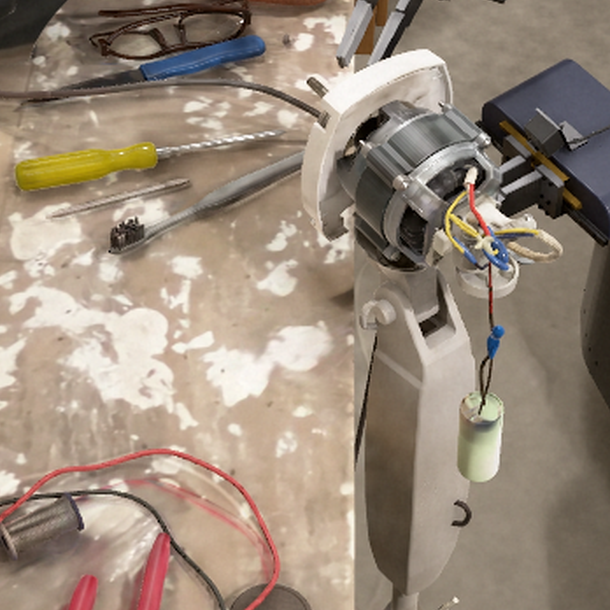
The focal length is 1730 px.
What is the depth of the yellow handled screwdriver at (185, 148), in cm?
139.4
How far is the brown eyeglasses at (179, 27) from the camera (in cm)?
149.5
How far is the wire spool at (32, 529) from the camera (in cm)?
114.0
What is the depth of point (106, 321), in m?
1.29
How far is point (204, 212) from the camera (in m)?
1.36
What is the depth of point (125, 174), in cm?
139.0
